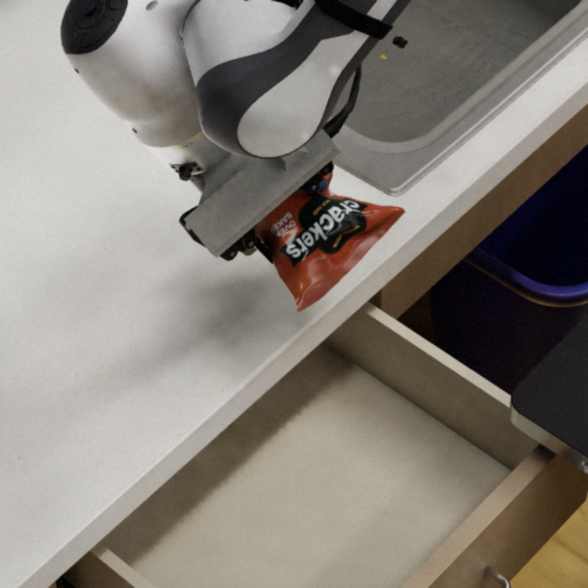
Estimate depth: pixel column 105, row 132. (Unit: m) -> 1.86
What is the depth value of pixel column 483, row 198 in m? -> 1.92
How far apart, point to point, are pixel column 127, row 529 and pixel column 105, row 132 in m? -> 0.40
